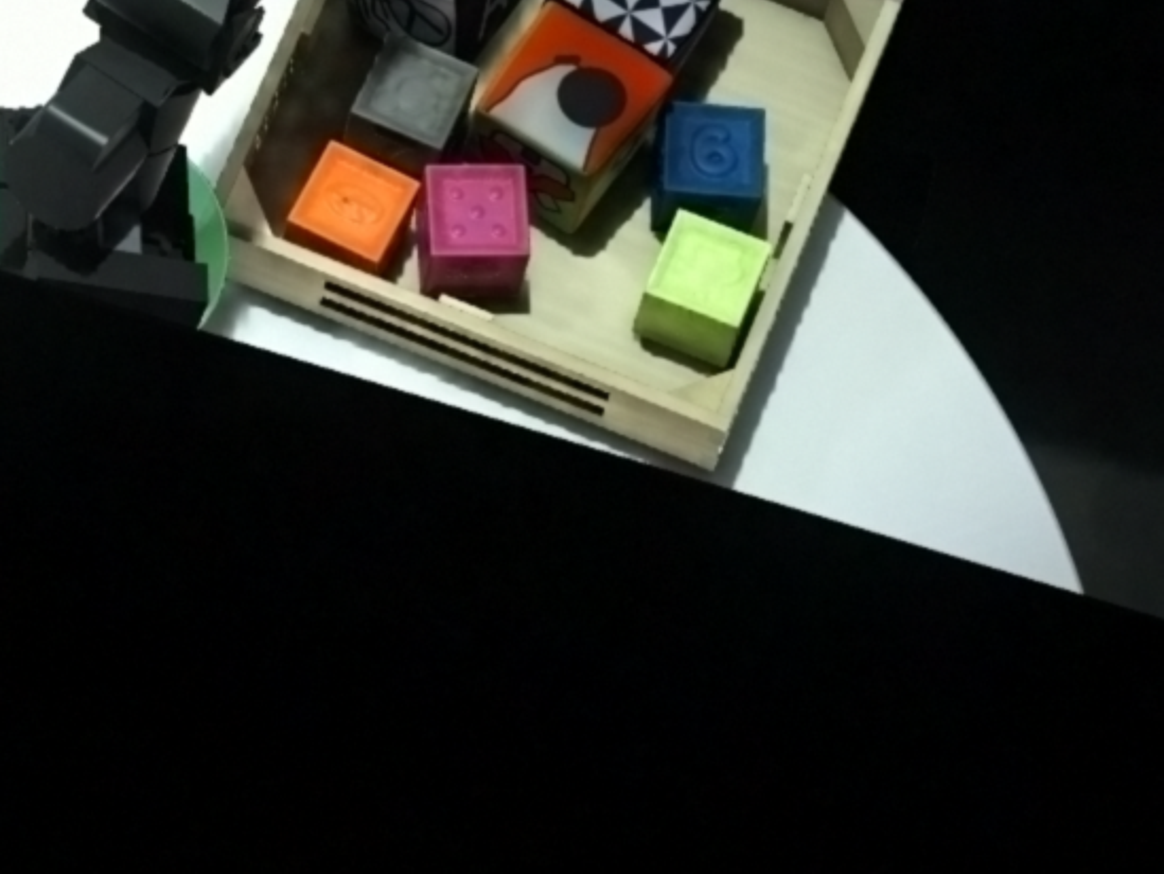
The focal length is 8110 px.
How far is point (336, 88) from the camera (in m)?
4.38
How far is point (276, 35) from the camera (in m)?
4.39
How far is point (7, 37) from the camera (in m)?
4.38
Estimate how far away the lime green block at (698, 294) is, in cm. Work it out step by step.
True span ≈ 7.3 cm
Edges: (677, 349), (725, 227)
Apparent span = √((725 − 677)² + (349 − 227)²) = 131 px
Distance from the camera = focal length × true span / apparent span = 8110 × 7.3 / 131 = 451.9 cm
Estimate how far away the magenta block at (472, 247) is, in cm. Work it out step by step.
True span ≈ 7.4 cm
Edges: (472, 165), (472, 296)
Apparent span = 296 − 165 = 131 px
Distance from the camera = focal length × true span / apparent span = 8110 × 7.4 / 131 = 458.1 cm
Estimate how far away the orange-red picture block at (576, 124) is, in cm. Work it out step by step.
True span ≈ 8.9 cm
Edges: (496, 71), (629, 160)
Apparent span = √((629 − 496)² + (160 − 71)²) = 160 px
Distance from the camera = focal length × true span / apparent span = 8110 × 8.9 / 160 = 451.1 cm
